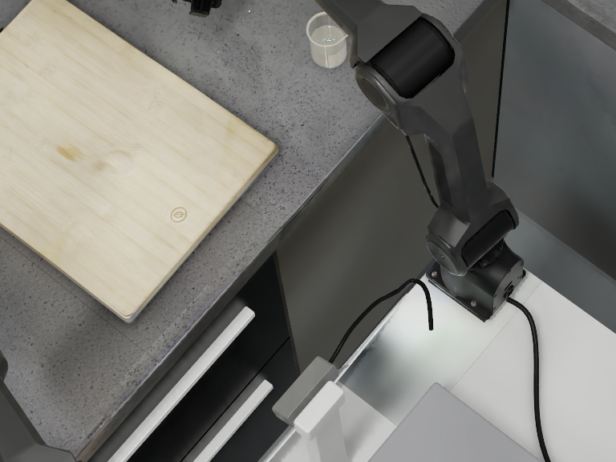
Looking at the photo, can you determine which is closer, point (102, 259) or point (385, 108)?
point (385, 108)

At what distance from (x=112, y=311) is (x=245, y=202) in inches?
8.04

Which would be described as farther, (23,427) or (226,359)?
(226,359)

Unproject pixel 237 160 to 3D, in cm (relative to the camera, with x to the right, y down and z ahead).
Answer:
(-8.3, -8.3, 201.5)

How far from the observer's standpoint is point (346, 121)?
6.725ft

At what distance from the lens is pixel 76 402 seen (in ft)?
6.321

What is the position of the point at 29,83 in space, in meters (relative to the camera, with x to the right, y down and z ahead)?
(-0.339, -0.180, 2.074)

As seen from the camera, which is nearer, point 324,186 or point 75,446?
point 75,446

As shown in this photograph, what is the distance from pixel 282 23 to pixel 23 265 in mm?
438

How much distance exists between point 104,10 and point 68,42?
0.071 m

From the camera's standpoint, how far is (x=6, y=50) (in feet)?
6.873

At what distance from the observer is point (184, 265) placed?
6.518ft

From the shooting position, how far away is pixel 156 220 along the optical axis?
199.0 centimetres

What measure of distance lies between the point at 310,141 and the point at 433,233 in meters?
0.227

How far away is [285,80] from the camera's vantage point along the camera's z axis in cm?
207.7

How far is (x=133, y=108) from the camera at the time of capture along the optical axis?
6.730 ft

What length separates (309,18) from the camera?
6.924 ft
